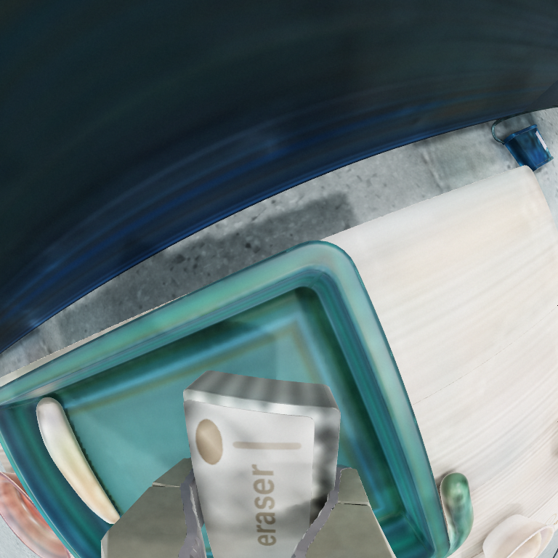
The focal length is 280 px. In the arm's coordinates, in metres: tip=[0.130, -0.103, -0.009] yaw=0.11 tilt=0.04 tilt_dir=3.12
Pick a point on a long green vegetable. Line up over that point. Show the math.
Long green vegetable: pixel (458, 492)
Where the gripper would land: (273, 427)
Offset right in the picture ≈ 0.161 m
Offset up in the picture ≈ -0.075 m
Picture right, in the arm's axes = (cos(yaw), sin(yaw)) = (cos(0.11), sin(0.11)) = (0.994, 0.110)
Picture up, in the arm's axes = (-sin(yaw), cos(yaw)) = (-0.110, 0.994)
Move = offset right × picture right + offset up × picture up = 0.161 × (0.994, 0.110) + (-0.075) × (-0.110, 0.994) = (0.168, -0.057) m
Goal = tip + move = (0.130, -0.103) + (0.168, -0.057) = (0.298, -0.160) m
Distance to move = √(0.168² + (-0.057)²) = 0.177 m
Lined up already (within 0.02 m)? 0.177 ≥ 0.02, so no
